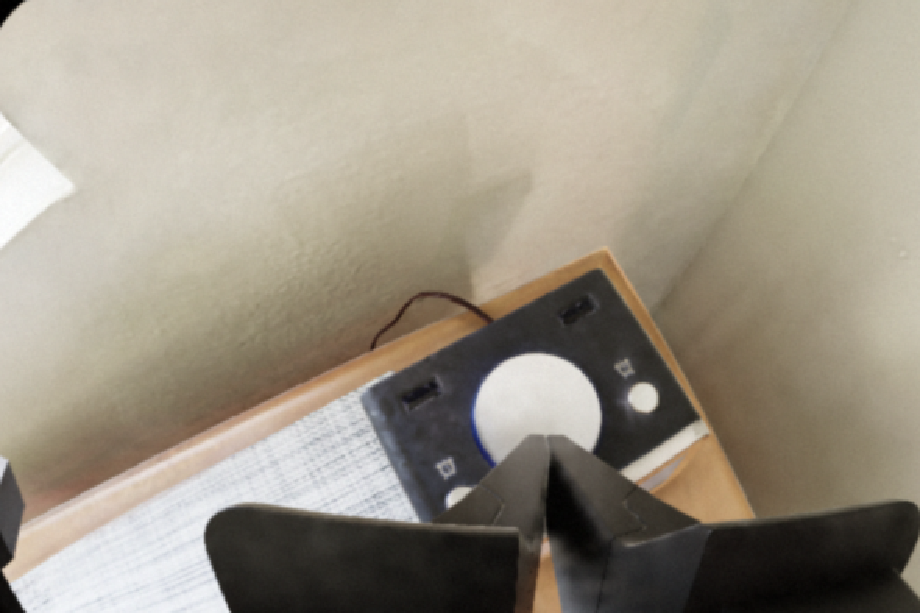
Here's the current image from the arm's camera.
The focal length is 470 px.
### What left-right and up-down translation of the end effector aligns it with point (x=523, y=222), leaving depth alone?
0.0in to the left / 2.0in up.

### Point (x=362, y=248): left or right of the hand?
Left.

### Quick one: depth of point (x=523, y=222)?
12.9in.

### Gripper vs point (x=362, y=248) in the camera picture: move up or move down to point straight at it?
Up.

